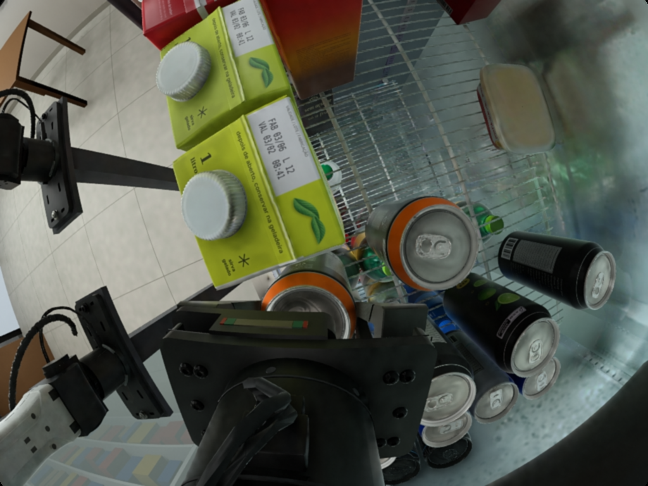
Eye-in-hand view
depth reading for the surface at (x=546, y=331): 168 mm.
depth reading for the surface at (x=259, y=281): 1500 mm.
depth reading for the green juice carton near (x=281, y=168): 115 mm.
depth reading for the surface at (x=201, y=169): 125 mm.
